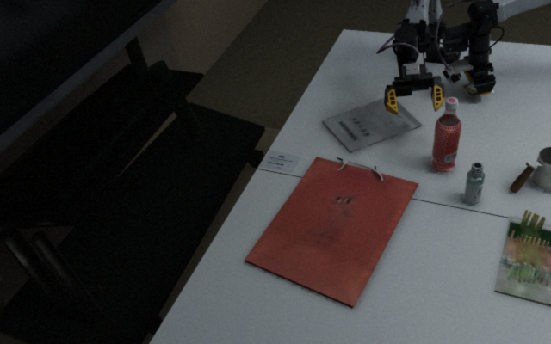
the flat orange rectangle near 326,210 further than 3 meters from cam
No.
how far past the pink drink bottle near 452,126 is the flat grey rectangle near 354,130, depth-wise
0.27 meters.
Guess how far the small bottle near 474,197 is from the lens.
1.28 meters.
